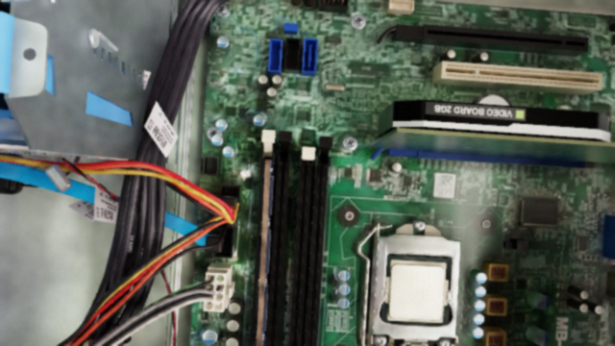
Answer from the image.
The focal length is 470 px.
I need the actual distance from the cpu chip near (x=407, y=289) to the ram module near (x=263, y=246), not the on-screen one.
A: 22 cm B: 15 cm
-> B
Which is farther from the spot the photo was taken from, the cpu chip near (x=407, y=289) or the ram module near (x=263, y=246)?
A: the ram module B: the cpu chip
-> B
Would the spot at (x=507, y=264) be more than 10 cm from the camera in this shot?
A: No B: Yes
-> B
Is the spot at (x=580, y=136) nearer to the point the photo was taken from than the spot at (x=91, y=88)?
A: No B: Yes
-> A
How far off is the spot at (x=560, y=123) from whoever took this picture?
A: 41 cm B: 90 cm C: 19 cm
-> C
